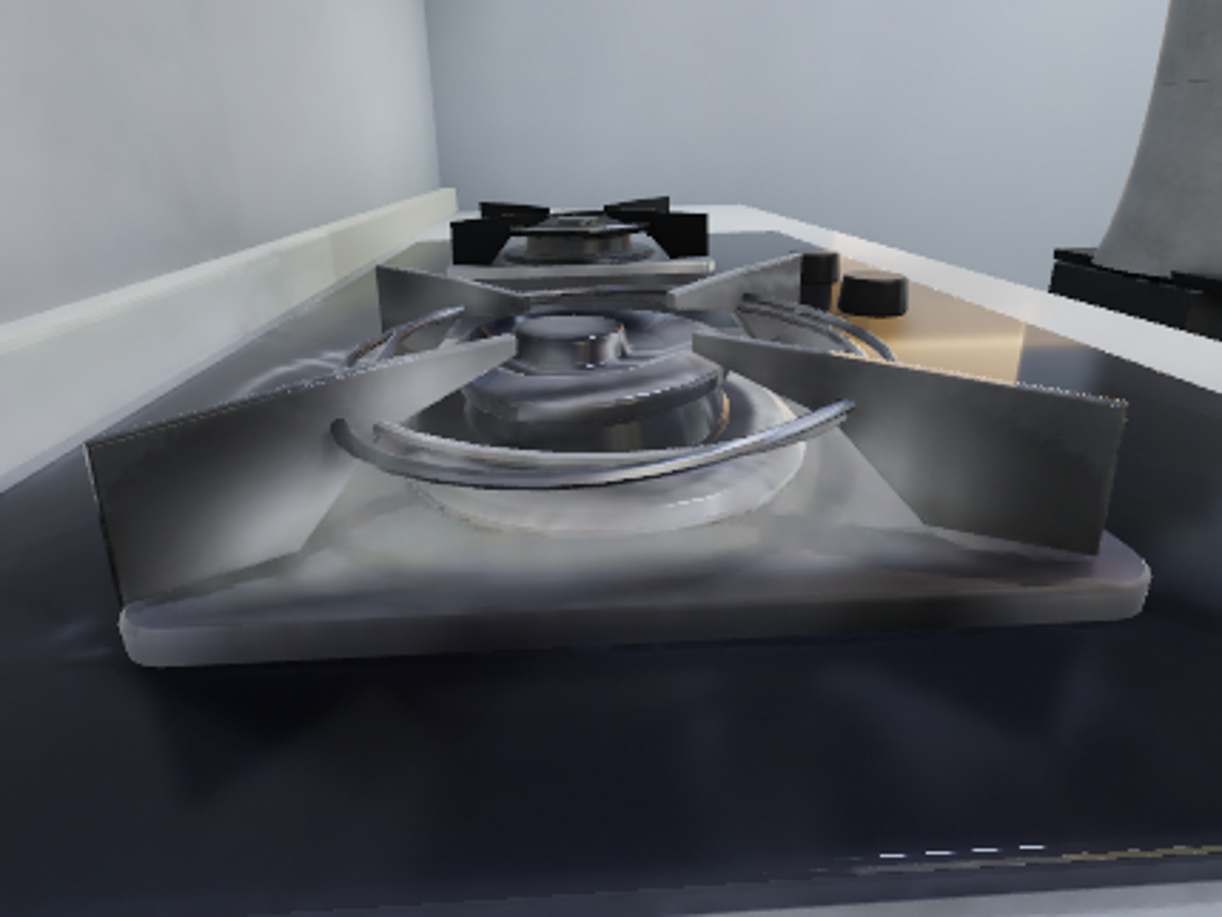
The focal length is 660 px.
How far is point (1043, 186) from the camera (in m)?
1.30
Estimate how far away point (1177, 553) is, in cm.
15.9
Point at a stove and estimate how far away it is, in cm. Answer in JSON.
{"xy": [918, 437], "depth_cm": 16.0}
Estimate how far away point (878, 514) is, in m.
0.18
